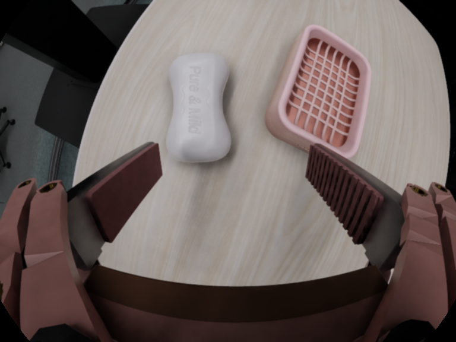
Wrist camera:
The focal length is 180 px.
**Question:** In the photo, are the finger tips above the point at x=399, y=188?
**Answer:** Yes.

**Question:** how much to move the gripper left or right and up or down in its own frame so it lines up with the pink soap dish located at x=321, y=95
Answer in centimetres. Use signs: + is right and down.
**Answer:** [8.8, -4.1]

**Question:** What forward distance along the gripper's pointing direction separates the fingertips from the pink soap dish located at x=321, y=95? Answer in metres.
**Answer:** 0.067

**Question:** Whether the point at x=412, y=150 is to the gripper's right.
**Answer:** Yes.

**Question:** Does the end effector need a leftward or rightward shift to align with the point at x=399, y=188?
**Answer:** right

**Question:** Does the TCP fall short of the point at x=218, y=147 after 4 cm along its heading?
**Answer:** No.

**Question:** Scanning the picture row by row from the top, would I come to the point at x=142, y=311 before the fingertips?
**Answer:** No.

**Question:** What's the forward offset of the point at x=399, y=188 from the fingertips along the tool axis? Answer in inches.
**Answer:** 1.7

